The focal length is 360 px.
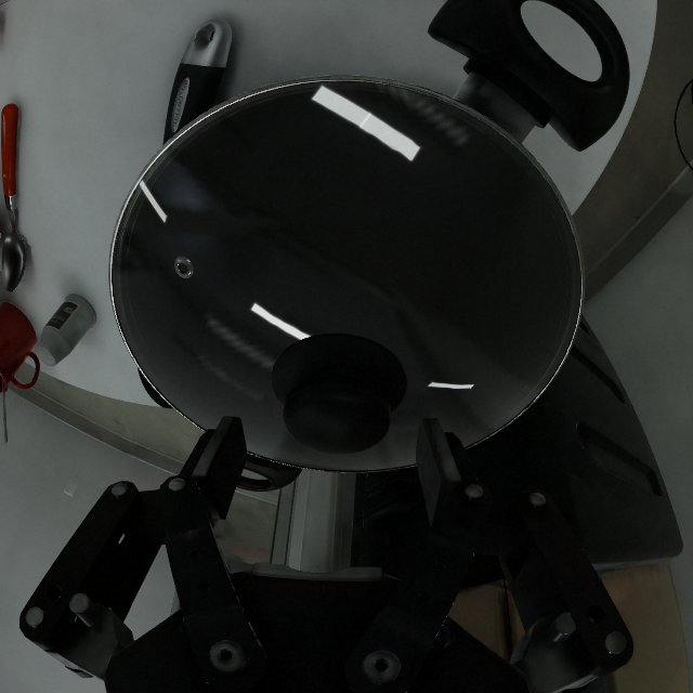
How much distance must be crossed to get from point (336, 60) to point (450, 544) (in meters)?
0.24

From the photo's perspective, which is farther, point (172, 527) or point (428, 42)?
point (428, 42)

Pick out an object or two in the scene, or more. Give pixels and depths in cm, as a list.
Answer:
- grey pepper pot (65, 323): 26.6 cm
- red-handled spoon (11, 248): 24.3 cm
- black serving spoon (204, 67): 14.9 cm
- glass pot lid (433, 270): 12.3 cm

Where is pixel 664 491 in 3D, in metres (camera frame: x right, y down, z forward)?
(0.589, 0.268, 0.433)

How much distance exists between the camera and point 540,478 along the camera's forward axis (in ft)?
0.88

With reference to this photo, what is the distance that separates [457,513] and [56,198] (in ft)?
1.17

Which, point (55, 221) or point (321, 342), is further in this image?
point (55, 221)

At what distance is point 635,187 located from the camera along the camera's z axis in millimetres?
797

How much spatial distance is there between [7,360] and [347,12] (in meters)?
0.46

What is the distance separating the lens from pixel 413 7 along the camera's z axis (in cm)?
13.8

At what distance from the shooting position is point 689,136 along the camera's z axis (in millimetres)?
624

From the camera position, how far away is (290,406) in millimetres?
135

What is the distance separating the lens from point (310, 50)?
0.529ft

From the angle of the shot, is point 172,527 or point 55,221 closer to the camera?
point 172,527

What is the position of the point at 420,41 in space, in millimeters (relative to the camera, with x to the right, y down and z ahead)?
(44, -182, 154)

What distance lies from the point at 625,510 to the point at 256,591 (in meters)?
0.43

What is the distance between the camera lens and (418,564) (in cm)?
6.5

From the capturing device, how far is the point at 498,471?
318 millimetres
